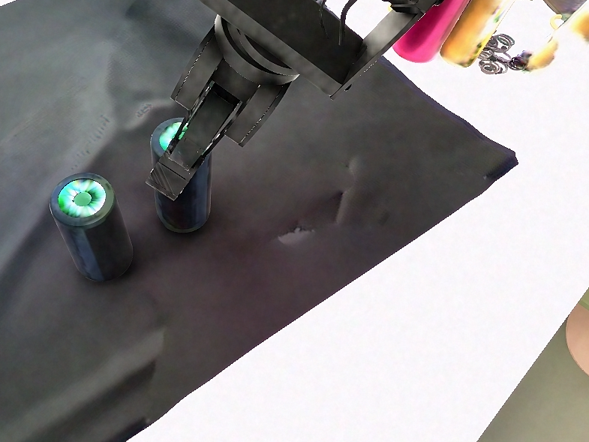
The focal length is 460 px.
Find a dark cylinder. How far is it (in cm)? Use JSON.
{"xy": [95, 242], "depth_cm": 36.7}
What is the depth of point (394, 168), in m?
0.540
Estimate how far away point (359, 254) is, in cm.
47.8
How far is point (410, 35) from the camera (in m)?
0.610
